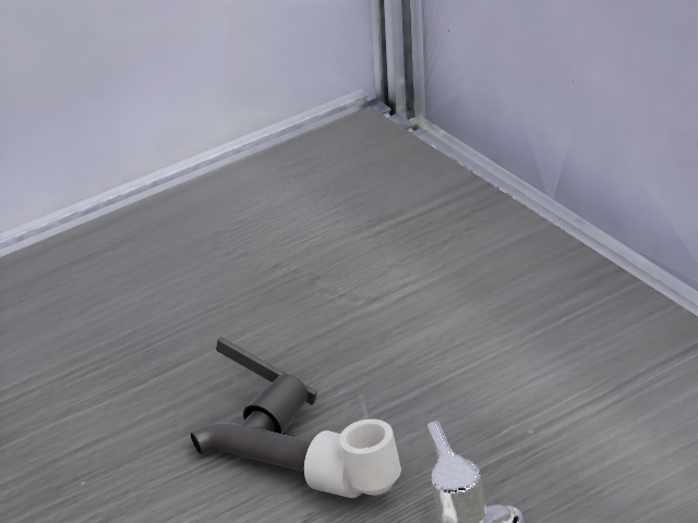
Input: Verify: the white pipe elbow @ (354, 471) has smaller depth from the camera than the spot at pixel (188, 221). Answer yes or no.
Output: yes
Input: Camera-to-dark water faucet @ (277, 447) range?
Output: Around 5.7 feet.
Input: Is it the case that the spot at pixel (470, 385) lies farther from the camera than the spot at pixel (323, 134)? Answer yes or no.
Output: no
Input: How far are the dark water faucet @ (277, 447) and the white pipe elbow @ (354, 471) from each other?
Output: Best guess: 0.2 feet.
